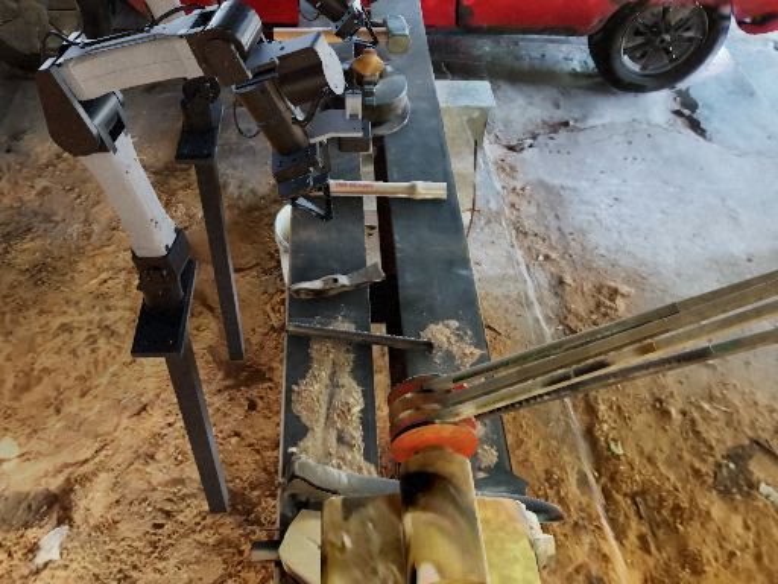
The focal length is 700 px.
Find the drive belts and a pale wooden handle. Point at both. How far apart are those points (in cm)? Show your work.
Drive belts: pixel (455, 379), depth ≈ 68.8 cm
Pale wooden handle: pixel (412, 189), depth ≈ 140.8 cm
Offset in the image plane ≈ 29.4 cm
Depth offset = 140.8 − 68.8 = 72.0 cm
Distance = √(offset in the image plane² + depth offset²) = √(29.4² + 72.0²) = 77.8 cm
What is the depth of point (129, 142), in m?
0.967
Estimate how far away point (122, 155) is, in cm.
95.0
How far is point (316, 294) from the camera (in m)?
1.223
